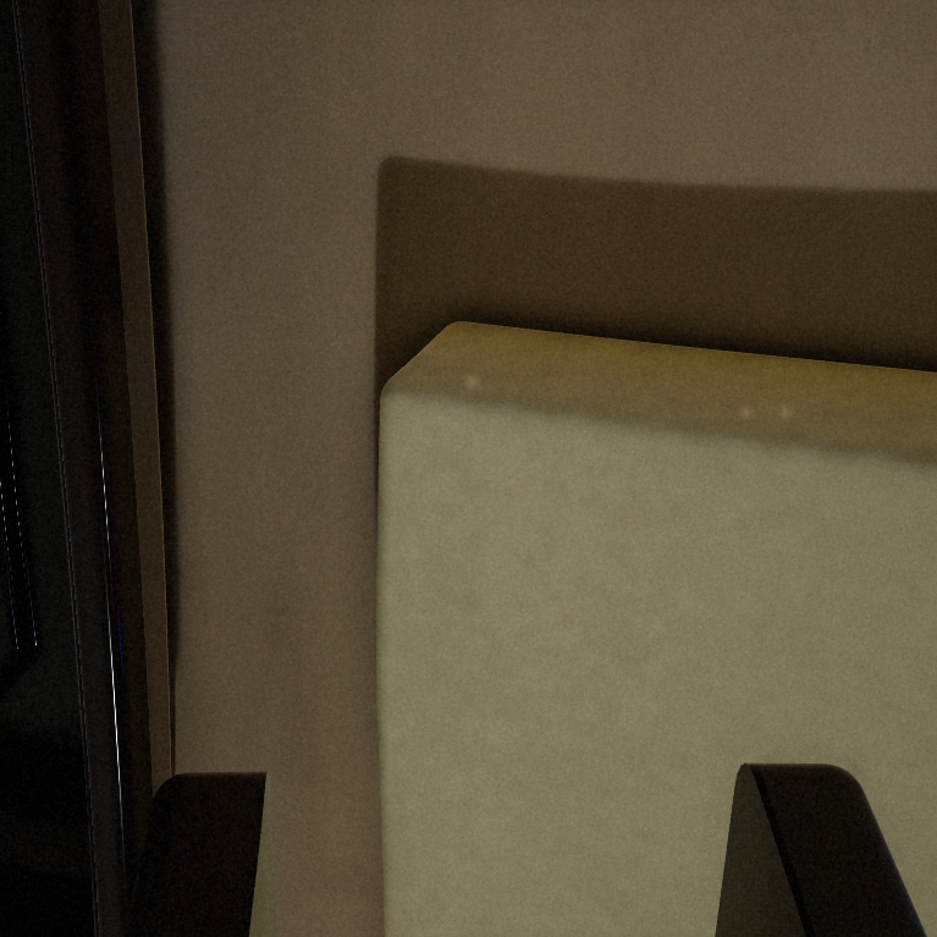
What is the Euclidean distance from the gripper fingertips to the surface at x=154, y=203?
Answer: roughly 0.109 metres
